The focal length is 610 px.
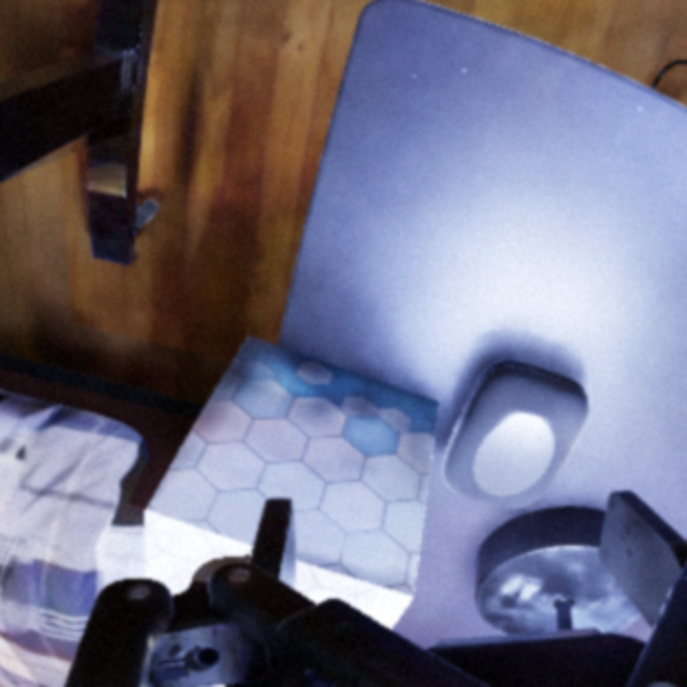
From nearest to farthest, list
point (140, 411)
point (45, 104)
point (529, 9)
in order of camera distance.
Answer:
point (45, 104) < point (529, 9) < point (140, 411)

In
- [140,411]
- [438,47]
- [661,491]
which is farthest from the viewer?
[140,411]

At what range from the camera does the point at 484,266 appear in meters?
0.276

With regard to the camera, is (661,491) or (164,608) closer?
(164,608)

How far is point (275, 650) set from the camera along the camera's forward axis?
0.291ft

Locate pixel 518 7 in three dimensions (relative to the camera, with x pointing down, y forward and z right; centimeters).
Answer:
(-48.1, 75.2, 23.6)

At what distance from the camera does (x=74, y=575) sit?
65.2 cm

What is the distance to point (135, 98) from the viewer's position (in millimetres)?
808

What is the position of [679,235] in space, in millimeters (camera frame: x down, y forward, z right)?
(-54, 246, 150)

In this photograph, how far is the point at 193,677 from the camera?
99mm

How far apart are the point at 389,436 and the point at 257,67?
0.764 m

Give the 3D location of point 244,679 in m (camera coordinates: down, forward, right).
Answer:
(0.064, 0.103, -0.020)

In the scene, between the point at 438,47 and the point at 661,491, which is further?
the point at 661,491

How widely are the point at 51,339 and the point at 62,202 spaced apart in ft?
1.111

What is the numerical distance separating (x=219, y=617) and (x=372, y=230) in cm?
20.8

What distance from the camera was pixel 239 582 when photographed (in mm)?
104

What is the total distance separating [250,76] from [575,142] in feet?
2.495

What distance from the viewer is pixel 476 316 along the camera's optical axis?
29.2 centimetres

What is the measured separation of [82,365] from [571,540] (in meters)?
1.186

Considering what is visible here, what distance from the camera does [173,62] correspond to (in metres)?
0.884

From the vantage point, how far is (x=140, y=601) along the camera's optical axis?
9.7 centimetres

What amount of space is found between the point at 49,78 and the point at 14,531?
0.555 m
